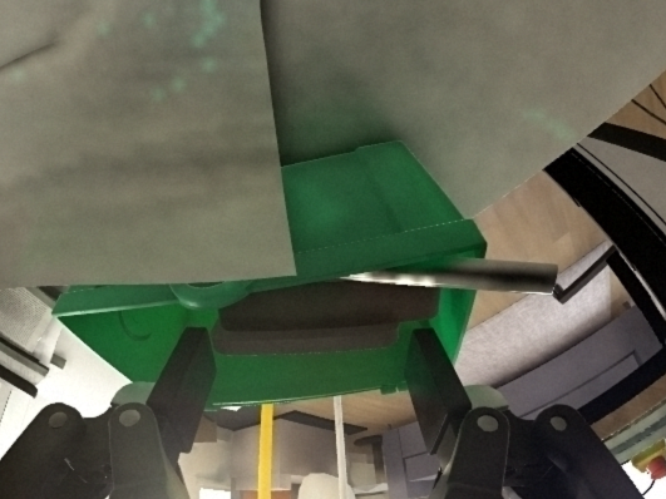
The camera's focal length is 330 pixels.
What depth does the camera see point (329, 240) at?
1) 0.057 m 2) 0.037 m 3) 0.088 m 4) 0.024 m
3

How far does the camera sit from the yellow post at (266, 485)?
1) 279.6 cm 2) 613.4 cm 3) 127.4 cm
3

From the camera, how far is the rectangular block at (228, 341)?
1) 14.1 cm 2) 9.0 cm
2

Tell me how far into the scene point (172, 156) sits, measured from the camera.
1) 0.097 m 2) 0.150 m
1

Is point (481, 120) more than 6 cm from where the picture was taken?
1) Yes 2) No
1

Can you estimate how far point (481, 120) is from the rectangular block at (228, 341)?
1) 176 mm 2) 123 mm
2

